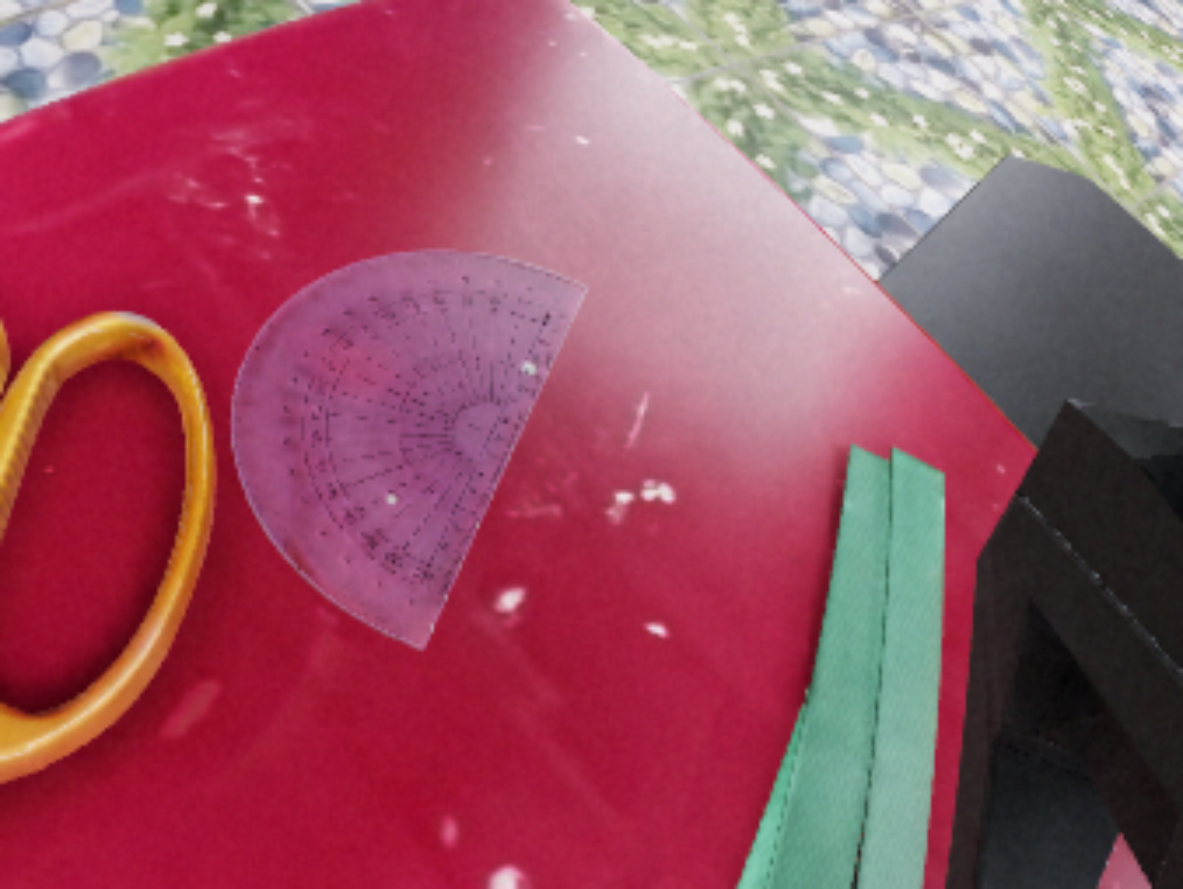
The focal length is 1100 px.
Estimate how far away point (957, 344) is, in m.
0.650
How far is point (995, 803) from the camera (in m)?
0.086
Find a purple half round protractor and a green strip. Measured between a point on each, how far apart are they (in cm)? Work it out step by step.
Purple half round protractor: at (341, 386), depth: about 21.8 cm
Green strip: at (911, 708), depth: about 21.6 cm
Gap in the image plane: about 13.3 cm
Depth gap = 21.8 - 21.6 = 0.2 cm
Distance = sqrt(gap in the image plane^2 + depth gap^2) = sqrt(13.3^2 + 0.2^2) = 13.3 cm
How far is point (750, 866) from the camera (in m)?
0.191
